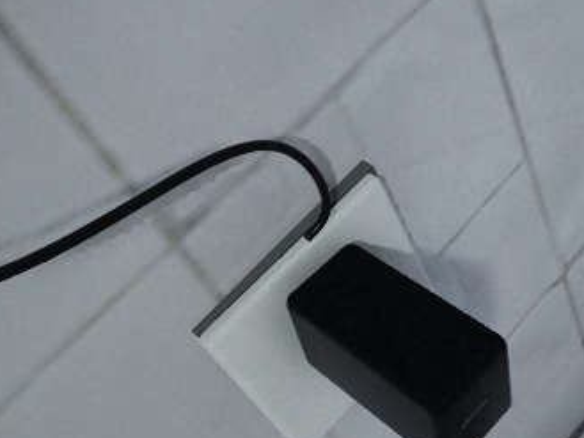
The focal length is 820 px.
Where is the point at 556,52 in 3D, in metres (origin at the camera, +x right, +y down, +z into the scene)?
(0.116, -0.073, 0.352)

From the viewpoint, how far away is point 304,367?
0.313m

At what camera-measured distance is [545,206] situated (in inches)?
15.57

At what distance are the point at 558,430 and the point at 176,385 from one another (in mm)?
302

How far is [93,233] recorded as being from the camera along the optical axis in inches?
8.11

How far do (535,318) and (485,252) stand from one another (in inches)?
2.97

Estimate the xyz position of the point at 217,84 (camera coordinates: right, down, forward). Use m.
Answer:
(-0.023, -0.041, 0.249)

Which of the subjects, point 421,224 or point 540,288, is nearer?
point 421,224

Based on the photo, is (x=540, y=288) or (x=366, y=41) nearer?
(x=366, y=41)

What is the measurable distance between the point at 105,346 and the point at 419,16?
0.512ft

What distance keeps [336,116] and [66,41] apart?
103mm

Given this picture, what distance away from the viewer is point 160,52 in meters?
0.233

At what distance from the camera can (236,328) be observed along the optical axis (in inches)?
11.12

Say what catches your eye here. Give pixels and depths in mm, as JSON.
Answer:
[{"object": "black power adapter", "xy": [378, 321], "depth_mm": 266}]

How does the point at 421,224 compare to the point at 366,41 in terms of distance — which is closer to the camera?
the point at 366,41

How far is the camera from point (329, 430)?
1.165 feet

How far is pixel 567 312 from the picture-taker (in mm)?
452

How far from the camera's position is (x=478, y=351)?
25.0 centimetres
